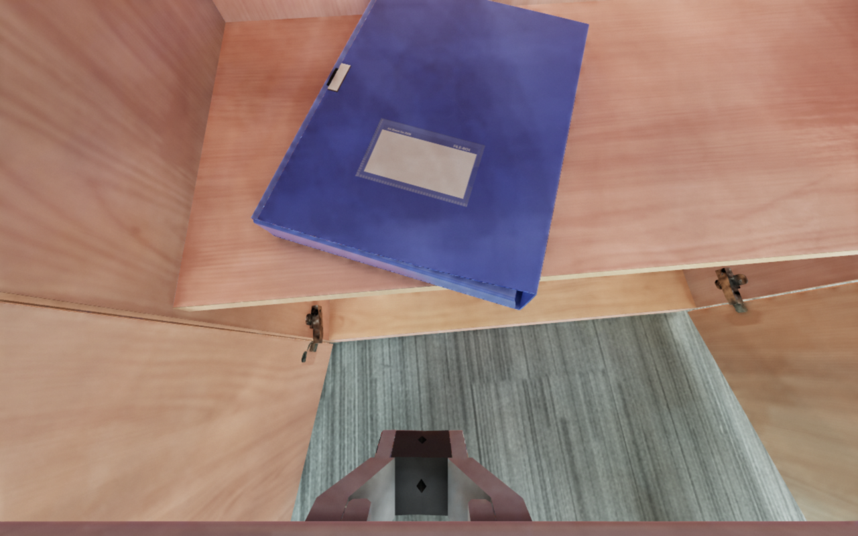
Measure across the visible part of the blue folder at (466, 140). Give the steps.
True size ≈ 23.4 cm
Endpoints: (317, 96), (561, 169)
Apparent size = sqrt((561 - 317)^2 + (169 - 96)^2) = 255 px
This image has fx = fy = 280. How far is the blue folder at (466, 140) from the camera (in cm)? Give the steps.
Depth = focal length * true size / apparent size = 280 * 23.4 / 255 = 25.7 cm
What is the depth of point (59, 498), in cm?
17.9
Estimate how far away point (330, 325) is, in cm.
64.0
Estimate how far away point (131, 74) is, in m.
0.226
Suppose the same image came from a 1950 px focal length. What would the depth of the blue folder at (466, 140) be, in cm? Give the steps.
Depth = focal length * true size / apparent size = 1950 * 23.4 / 255 = 178.9 cm
